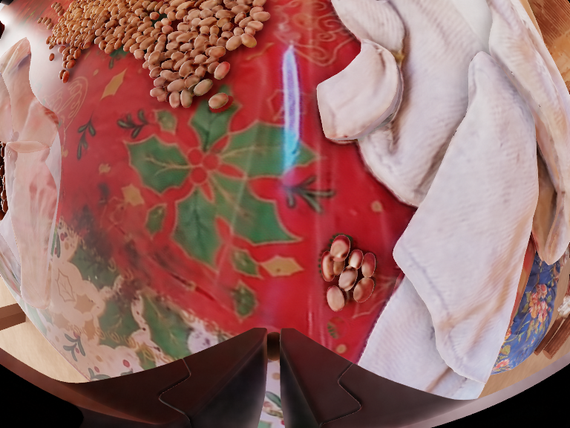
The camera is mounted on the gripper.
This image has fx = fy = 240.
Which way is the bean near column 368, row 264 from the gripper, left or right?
Right
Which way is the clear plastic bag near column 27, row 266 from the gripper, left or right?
Left
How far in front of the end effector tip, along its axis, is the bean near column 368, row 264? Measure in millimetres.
25 millimetres
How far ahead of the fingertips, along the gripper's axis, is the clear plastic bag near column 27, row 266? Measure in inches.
0.7 inches
